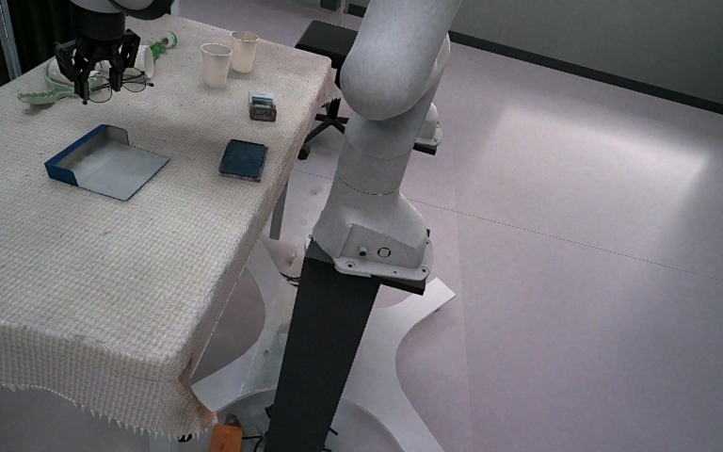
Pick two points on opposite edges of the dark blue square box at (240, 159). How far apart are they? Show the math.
Physical span ~ 8.6 cm
Opposite edges: (221, 156), (264, 164)
Apparent span = sqrt((264 - 221)**2 + (164 - 156)**2) = 44 px
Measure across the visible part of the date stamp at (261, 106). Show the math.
Physical span ~ 6.6 cm
Opposite edges: (247, 105), (275, 107)
Apparent span = sqrt((275 - 247)**2 + (107 - 105)**2) = 28 px
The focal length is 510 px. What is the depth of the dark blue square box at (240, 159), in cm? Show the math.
Distance = focal length * physical span / apparent span = 510 * 8.6 / 44 = 99.7 cm
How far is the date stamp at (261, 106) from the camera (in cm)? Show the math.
Distance = focal length * physical span / apparent span = 510 * 6.6 / 28 = 120.2 cm
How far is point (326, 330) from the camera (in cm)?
97.3
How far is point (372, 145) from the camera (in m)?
0.75
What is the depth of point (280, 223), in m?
1.91
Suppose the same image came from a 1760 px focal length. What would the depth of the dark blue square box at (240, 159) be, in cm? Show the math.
Distance = focal length * physical span / apparent span = 1760 * 8.6 / 44 = 344.0 cm
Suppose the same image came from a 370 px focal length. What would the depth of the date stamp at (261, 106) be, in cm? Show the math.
Distance = focal length * physical span / apparent span = 370 * 6.6 / 28 = 87.2 cm
